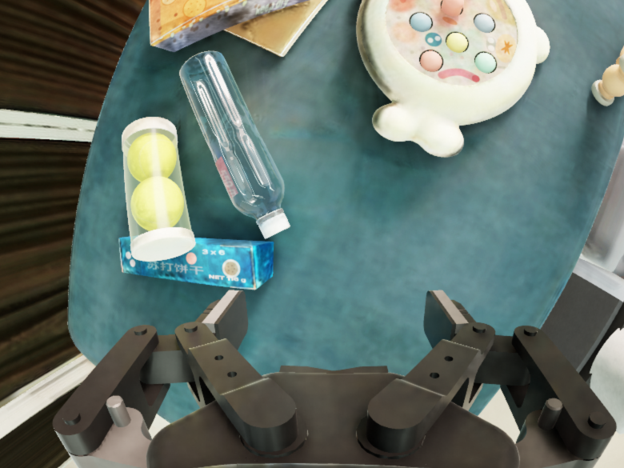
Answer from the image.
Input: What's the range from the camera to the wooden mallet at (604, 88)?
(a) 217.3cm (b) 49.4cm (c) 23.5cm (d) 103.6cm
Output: (c)
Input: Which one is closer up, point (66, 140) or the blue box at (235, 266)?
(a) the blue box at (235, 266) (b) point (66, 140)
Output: (a)
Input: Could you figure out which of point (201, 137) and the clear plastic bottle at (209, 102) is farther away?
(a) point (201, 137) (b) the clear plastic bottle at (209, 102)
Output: (a)
